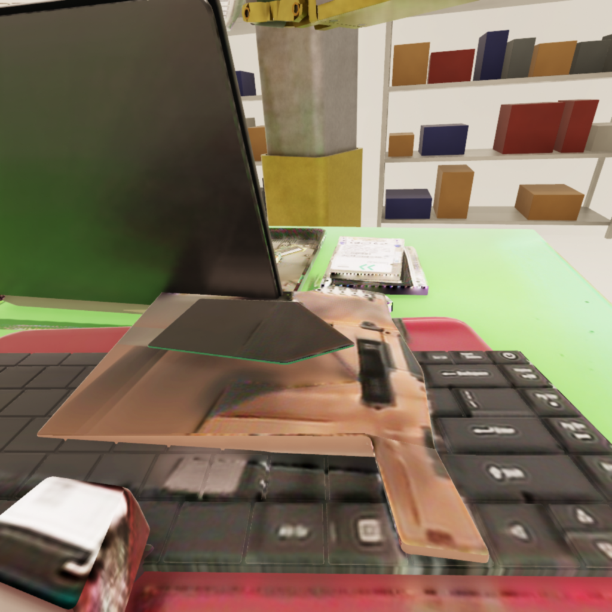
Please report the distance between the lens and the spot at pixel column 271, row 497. 11.1 centimeters.
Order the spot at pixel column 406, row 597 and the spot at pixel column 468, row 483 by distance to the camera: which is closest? The spot at pixel column 406, row 597.
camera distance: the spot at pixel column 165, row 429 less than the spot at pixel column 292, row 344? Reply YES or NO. YES.
